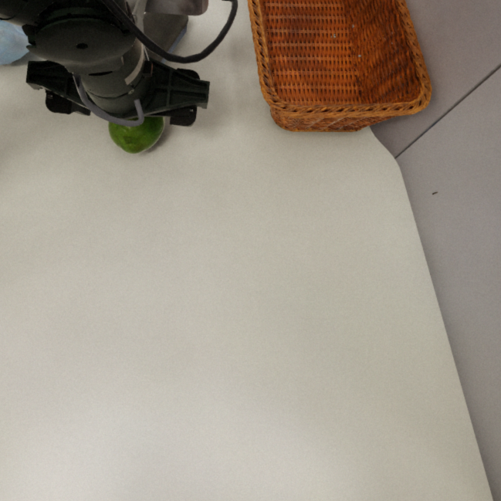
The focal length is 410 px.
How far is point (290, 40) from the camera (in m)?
0.556
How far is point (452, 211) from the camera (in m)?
0.439
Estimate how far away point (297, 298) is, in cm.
46.0
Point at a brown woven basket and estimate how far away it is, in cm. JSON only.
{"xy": [309, 73], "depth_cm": 53.9}
